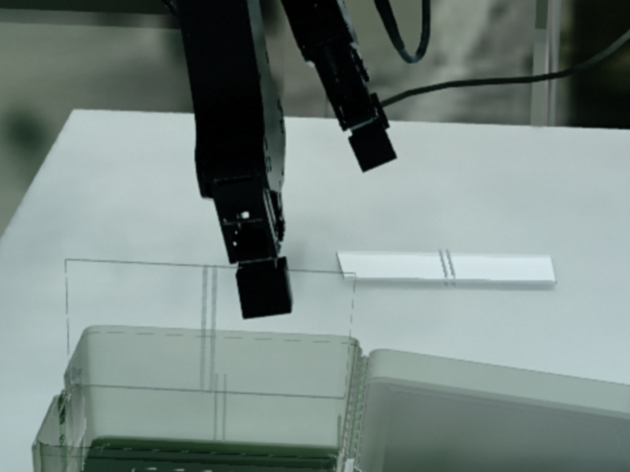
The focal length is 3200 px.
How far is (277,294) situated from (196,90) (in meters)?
0.085

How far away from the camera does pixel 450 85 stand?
2034 millimetres

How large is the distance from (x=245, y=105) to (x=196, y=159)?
0.030 metres

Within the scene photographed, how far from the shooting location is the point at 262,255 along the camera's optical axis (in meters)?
1.158

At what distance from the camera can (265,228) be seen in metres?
1.149

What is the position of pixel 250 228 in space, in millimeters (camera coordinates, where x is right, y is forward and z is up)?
(-24, 1175, 3)

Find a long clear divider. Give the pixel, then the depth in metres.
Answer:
[544,269], 1.574 metres

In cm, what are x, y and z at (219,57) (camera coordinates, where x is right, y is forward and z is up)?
(-3.4, 114.1, 6.4)

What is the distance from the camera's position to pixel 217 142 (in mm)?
1136

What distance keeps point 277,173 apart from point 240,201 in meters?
0.028

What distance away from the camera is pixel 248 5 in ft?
3.732

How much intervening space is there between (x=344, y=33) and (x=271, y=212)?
0.426 metres

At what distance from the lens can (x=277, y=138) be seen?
3.864 feet

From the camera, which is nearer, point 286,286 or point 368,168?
point 286,286

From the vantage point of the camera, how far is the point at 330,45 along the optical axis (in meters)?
1.499

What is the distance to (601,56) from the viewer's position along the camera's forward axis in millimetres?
2024

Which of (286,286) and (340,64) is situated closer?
(286,286)
